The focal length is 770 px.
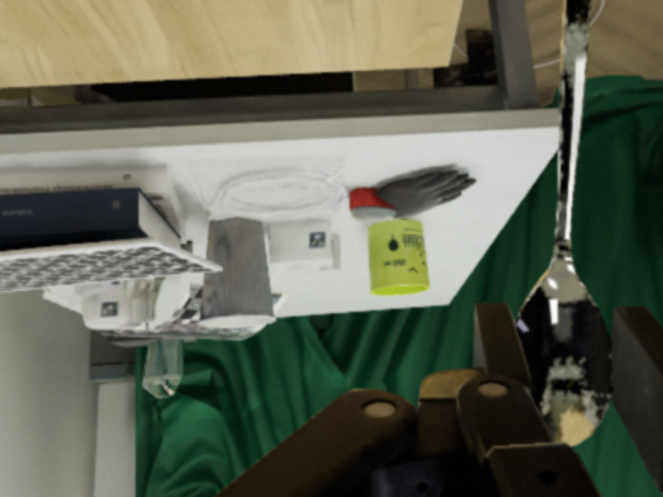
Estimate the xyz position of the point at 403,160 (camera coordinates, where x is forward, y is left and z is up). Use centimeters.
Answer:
(84.4, -7.9, 9.7)

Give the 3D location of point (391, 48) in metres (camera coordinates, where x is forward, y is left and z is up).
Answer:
(0.671, -0.053, 0.177)

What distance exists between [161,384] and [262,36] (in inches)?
61.28

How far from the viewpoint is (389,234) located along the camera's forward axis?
3.562 ft

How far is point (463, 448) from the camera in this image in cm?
11.8

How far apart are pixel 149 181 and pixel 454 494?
2.399ft

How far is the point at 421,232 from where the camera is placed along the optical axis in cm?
110.3

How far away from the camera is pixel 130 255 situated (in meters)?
0.809

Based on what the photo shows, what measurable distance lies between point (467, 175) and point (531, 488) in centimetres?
79.9

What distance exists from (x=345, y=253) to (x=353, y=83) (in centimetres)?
51.6

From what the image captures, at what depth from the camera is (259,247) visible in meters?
1.022

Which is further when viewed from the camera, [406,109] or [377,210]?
[377,210]

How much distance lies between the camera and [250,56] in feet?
2.220

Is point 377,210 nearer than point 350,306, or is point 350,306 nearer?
point 377,210

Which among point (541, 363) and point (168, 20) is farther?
point (168, 20)

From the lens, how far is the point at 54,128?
2.713 feet

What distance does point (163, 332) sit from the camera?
1.535 meters
